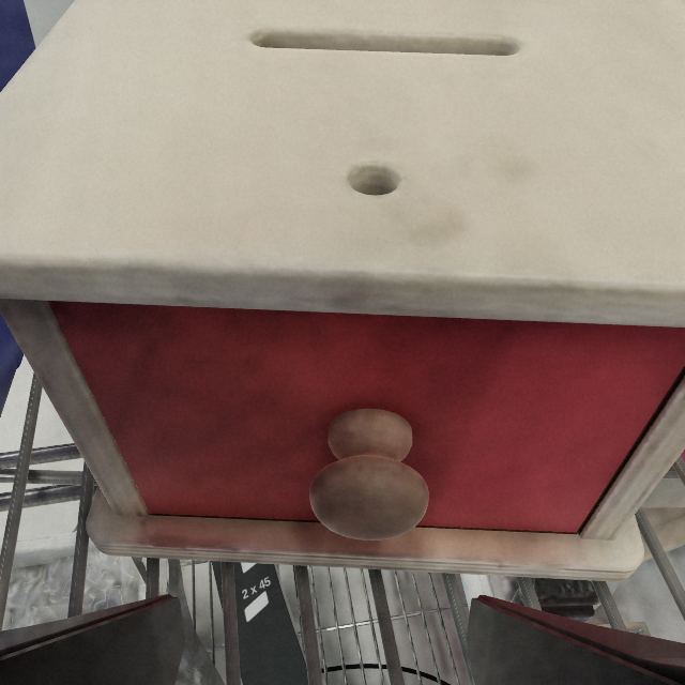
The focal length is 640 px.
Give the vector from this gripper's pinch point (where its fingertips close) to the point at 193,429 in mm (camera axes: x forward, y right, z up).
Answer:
(25, -30, 30)

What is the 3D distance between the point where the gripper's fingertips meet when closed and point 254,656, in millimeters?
540

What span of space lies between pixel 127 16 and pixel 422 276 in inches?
4.16

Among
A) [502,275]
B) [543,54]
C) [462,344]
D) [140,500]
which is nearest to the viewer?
[502,275]

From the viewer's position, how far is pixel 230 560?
0.569 feet

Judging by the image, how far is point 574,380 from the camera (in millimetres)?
123

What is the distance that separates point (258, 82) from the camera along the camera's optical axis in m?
0.128

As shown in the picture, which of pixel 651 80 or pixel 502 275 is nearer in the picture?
pixel 502 275

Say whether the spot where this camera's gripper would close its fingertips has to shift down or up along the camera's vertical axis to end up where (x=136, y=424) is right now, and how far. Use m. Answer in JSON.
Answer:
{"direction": "up", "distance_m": 0.032}

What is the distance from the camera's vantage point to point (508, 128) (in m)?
0.117

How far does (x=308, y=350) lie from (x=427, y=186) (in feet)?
0.121

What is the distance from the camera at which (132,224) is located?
9.8 cm

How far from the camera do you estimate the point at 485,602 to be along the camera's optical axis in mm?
105

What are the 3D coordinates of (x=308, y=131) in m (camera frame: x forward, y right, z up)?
(0.116, -0.006, 0.038)

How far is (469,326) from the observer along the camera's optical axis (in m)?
0.113

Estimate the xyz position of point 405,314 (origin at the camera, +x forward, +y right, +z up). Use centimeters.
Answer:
(9.8, 1.0, 0.4)

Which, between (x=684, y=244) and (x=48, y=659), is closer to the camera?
(x=48, y=659)

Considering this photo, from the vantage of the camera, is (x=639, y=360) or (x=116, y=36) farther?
(x=116, y=36)

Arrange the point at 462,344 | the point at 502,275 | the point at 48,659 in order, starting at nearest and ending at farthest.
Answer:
the point at 48,659, the point at 502,275, the point at 462,344

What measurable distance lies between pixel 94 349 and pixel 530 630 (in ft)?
0.293

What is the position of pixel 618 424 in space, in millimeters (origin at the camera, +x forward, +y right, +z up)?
(133, 57, -17)

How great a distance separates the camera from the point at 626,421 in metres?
0.132

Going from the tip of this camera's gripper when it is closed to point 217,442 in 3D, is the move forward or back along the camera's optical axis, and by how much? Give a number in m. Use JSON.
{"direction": "forward", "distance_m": 0.029}

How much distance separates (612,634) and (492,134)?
8.4cm

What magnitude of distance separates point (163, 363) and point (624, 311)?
3.25 inches

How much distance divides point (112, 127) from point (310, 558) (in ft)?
0.378

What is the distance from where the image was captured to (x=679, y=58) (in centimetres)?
13.7
